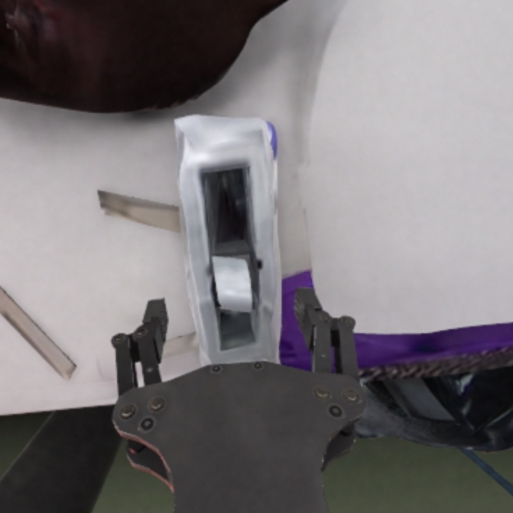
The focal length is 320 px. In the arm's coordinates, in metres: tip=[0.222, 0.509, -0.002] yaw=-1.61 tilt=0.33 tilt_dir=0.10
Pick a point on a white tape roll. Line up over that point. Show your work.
White tape roll: at (237, 296)
Where the gripper would land: (230, 286)
Gap right in the picture ≈ 0.004 m
Gap up in the picture ≈ -0.008 m
Picture right, in the arm's axes = (cos(yaw), sin(yaw)) = (cos(-1.61), sin(-1.61)) = (-0.039, -0.999)
Picture up, in the arm's axes = (-sin(yaw), cos(yaw)) = (0.999, -0.039)
Move = gap right × picture right + gap up × picture up = 0.004 × (-0.039, -0.999) + (-0.008) × (0.999, -0.039) = (-0.008, -0.004) m
New position = tip + move = (0.222, 0.509) + (-0.008, -0.004) = (0.214, 0.505) m
Length of the move = √((-0.008)² + (-0.004)²) = 0.009 m
Lined up before moving (within 0.02 m)? 0.009 < 0.02, so yes
